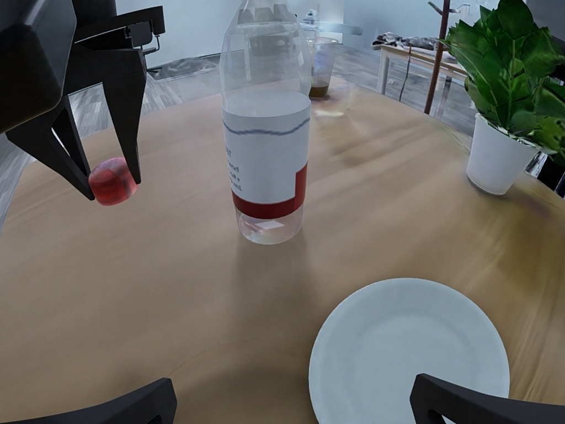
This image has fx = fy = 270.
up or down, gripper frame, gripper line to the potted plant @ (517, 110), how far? Target offset 16.4 cm up.
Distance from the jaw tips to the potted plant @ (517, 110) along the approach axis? Approximately 14.8 cm.
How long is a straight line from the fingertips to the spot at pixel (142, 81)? Approximately 14.2 cm.
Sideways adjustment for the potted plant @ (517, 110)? Probably 25.7 cm right.
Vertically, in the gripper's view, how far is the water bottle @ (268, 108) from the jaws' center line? Roughly 11.9 cm up.
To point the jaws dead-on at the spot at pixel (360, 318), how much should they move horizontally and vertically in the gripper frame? It's 5.1 cm right and 2.2 cm down.
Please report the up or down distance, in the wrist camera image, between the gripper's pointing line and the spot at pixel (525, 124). Moving 15.0 cm up aligns it.
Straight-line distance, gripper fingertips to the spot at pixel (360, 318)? That's about 11.4 cm.
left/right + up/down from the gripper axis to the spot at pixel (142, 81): Shift 6.7 cm left and 12.1 cm up.
